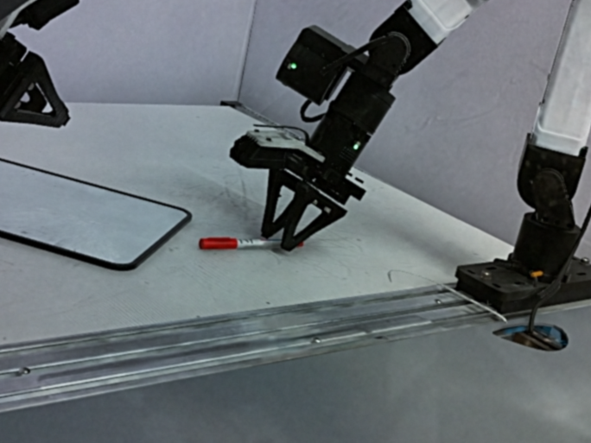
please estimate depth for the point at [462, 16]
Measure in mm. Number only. 1048
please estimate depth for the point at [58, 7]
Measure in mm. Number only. 917
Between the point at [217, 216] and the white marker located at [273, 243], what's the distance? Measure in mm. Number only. 102
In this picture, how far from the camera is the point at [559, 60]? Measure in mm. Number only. 1040
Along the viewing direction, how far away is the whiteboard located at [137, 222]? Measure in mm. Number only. 1101
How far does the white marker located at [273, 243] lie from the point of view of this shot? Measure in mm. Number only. 1121
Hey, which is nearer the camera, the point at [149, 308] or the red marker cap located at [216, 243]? point at [149, 308]
